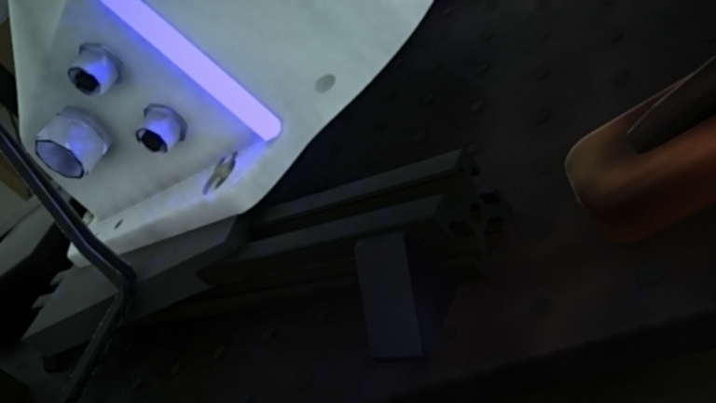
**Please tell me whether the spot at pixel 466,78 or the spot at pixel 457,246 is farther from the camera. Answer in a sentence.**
The spot at pixel 466,78 is more distant.

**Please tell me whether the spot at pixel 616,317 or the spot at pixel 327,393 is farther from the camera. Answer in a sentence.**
The spot at pixel 327,393 is more distant.

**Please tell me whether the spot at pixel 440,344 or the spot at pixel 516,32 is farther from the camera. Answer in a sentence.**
The spot at pixel 516,32 is more distant.

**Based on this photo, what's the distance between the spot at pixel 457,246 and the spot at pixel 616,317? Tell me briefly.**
Around 1.9 inches.

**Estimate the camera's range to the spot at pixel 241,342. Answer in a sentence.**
I'd say 9.3 inches.

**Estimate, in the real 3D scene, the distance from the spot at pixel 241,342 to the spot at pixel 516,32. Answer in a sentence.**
I get 6.1 inches.

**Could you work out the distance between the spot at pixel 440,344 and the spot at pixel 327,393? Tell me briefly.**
About 1.5 inches apart.

